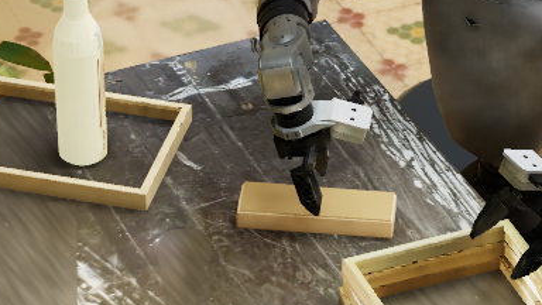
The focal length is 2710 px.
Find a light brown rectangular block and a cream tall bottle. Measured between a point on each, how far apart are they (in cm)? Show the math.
Light brown rectangular block: pixel (284, 202), depth ≈ 339.2 cm
Cream tall bottle: pixel (67, 44), depth ≈ 339.4 cm
Offset across the image ≈ 33.7 cm
Depth offset = 339.4 − 339.2 = 0.2 cm
Straight-line distance = √(offset across the image² + depth offset²) = √(33.7² + 0.2²) = 33.7 cm
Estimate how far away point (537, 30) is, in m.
3.374
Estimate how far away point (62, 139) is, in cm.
349.0
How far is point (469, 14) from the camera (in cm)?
342.2
